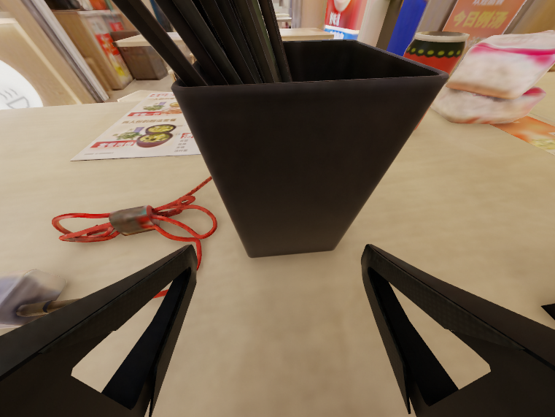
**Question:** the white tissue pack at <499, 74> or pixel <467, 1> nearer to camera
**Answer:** white tissue pack at <499, 74>

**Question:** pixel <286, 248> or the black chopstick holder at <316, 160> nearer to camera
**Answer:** black chopstick holder at <316, 160>

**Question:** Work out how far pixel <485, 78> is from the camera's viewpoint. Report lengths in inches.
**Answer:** 10.6

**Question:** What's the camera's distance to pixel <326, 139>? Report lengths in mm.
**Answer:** 65

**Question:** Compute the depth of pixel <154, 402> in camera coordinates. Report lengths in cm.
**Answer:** 6.5

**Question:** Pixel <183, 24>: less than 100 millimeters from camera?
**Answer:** Yes.

